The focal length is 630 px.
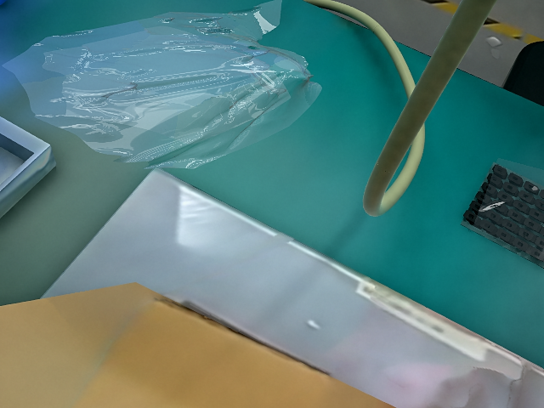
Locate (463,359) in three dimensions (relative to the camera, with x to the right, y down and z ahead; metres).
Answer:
(0.121, 0.098, 0.401)

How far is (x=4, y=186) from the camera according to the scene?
0.436m

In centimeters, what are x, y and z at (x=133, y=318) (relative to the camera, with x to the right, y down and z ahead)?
(-8.6, 7.1, 39.5)

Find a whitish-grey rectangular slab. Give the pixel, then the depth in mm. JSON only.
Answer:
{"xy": [314, 328], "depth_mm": 404}

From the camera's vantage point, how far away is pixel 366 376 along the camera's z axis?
0.390 m

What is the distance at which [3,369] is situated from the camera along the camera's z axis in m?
0.369

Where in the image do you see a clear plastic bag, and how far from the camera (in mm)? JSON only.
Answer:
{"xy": [171, 105], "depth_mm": 468}

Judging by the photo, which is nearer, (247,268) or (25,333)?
(25,333)

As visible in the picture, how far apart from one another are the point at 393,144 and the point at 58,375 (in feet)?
0.804

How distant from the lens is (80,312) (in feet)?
1.291

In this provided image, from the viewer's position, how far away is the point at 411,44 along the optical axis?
5.689ft

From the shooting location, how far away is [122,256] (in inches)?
16.58

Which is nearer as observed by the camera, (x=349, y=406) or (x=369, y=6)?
(x=349, y=406)

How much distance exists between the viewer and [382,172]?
0.263 m

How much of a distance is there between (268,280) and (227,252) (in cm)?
3.5

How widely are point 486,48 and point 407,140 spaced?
5.433 ft

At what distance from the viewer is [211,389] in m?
0.374

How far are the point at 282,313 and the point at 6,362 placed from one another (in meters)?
0.168

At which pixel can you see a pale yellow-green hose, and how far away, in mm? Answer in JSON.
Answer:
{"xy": [411, 114], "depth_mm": 227}

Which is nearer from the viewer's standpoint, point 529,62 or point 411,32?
point 529,62
